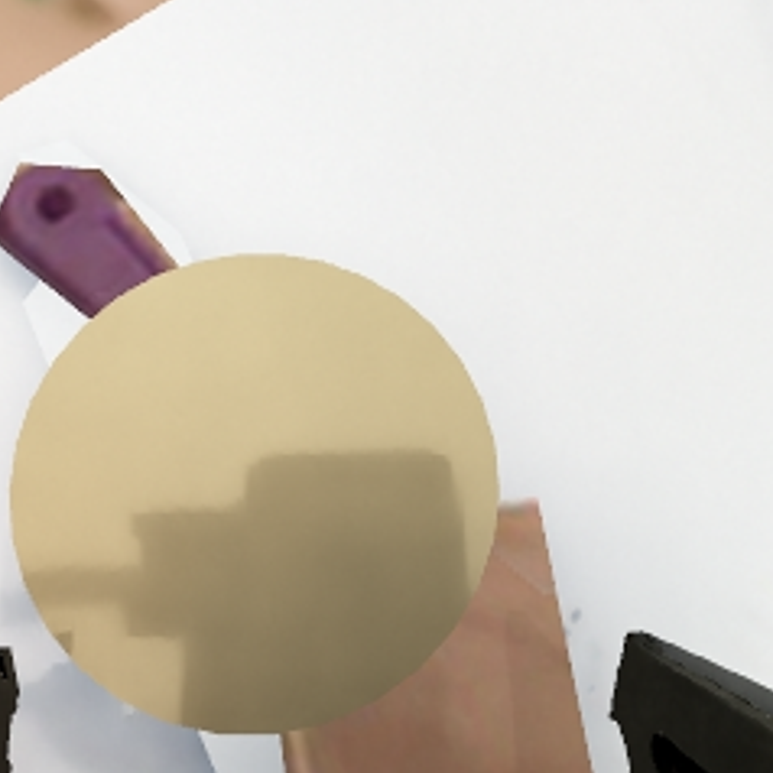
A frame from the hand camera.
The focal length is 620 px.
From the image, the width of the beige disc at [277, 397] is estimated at 4 inches.
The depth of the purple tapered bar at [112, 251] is 6 inches.
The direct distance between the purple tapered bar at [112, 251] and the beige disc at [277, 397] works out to 3 inches.
